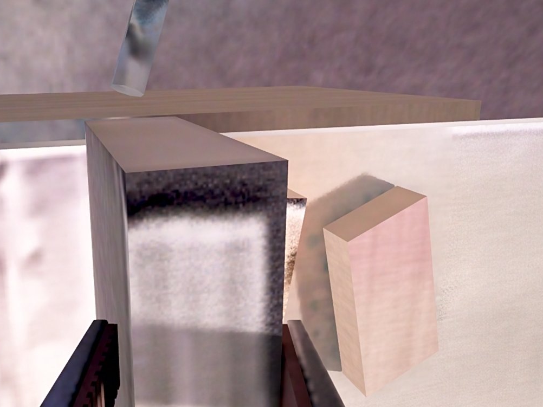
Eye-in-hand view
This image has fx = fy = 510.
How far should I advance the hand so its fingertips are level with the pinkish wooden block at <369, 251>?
95 mm more.
